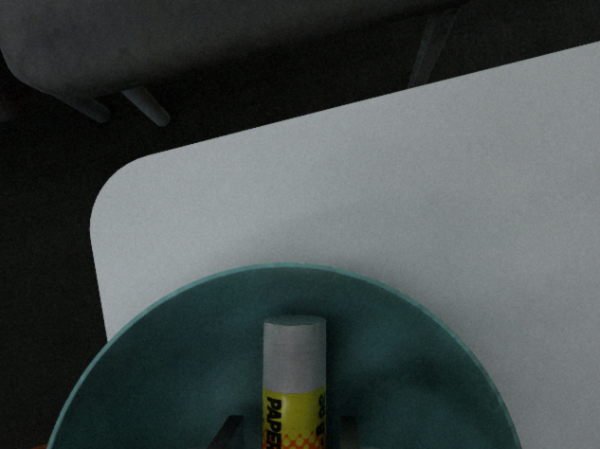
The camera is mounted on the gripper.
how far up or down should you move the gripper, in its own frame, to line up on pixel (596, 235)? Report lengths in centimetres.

up: 9.9

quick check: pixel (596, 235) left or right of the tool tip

right

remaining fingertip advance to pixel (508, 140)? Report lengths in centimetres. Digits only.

1.3

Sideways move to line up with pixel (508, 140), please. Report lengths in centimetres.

right: 11.9

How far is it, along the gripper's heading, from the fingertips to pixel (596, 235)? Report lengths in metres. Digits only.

0.013

